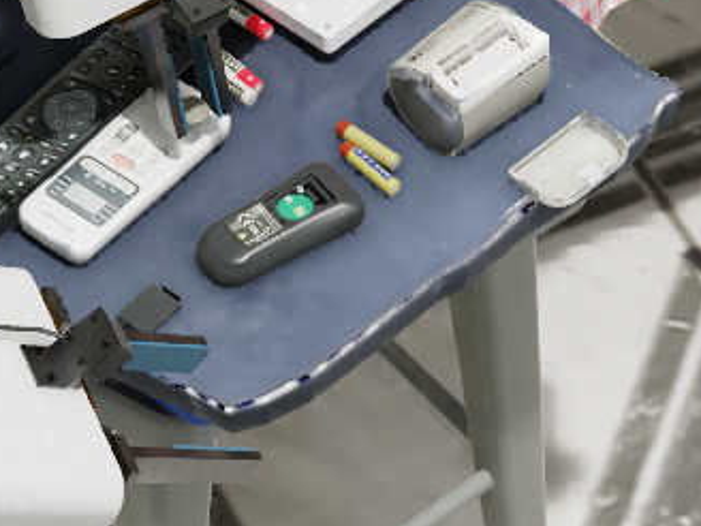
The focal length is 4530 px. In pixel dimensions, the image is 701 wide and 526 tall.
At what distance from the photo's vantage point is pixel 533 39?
8.271 feet

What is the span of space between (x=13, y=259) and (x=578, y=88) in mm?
337

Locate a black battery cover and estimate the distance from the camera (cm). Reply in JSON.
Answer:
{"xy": [159, 302], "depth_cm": 248.1}

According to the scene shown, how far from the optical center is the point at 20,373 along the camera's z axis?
2.246m

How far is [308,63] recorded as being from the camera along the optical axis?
2.594 meters

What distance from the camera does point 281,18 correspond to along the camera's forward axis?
2.593m

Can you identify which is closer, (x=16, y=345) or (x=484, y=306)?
(x=16, y=345)

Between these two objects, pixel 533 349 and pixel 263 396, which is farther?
pixel 533 349

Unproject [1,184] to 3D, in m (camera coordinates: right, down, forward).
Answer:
(-0.194, -0.043, 2.515)

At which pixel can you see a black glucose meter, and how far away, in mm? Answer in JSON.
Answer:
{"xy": [310, 221], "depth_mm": 2495}

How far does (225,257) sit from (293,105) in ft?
0.429

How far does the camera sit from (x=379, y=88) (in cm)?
258.0

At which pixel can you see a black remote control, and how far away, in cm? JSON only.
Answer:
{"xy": [116, 84], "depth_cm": 255.9}

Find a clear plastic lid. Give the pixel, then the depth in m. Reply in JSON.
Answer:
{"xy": [554, 169], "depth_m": 2.533}

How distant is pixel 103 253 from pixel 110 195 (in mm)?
32

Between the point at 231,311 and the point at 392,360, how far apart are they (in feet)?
1.482

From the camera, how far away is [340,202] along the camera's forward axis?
250.2 centimetres

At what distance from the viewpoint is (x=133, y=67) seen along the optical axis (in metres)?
2.566

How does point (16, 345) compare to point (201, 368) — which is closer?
point (16, 345)

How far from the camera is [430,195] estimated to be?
252.9 centimetres

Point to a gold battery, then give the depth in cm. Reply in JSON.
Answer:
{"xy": [347, 129], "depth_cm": 254.8}

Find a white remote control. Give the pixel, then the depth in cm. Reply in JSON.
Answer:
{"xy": [107, 169], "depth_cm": 252.3}

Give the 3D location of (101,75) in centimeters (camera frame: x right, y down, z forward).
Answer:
(-14.1, -10.6, 256.3)
